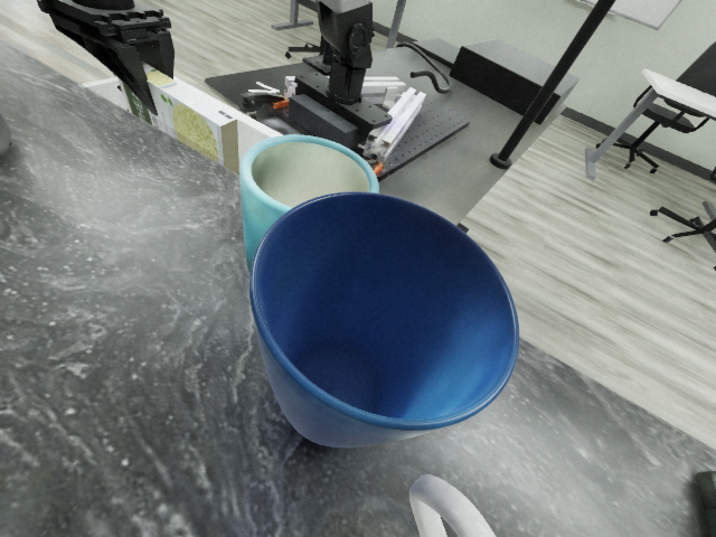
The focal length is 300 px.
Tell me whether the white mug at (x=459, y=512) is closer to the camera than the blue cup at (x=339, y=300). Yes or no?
Yes
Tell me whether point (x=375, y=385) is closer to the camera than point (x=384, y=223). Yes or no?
No
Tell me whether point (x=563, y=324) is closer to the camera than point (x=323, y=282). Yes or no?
No
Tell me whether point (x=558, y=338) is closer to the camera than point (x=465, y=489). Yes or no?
No
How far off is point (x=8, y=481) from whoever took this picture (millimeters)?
~129 millimeters
